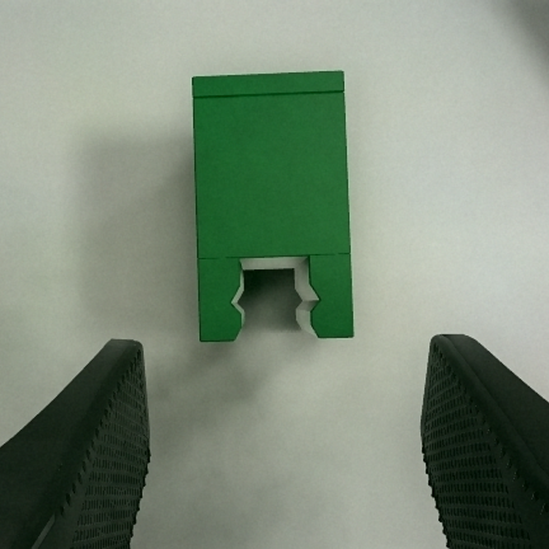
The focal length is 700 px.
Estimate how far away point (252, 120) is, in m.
0.128
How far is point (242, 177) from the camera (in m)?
0.128
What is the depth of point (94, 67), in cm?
17.5
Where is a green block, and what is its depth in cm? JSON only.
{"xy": [290, 214], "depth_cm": 12.7}
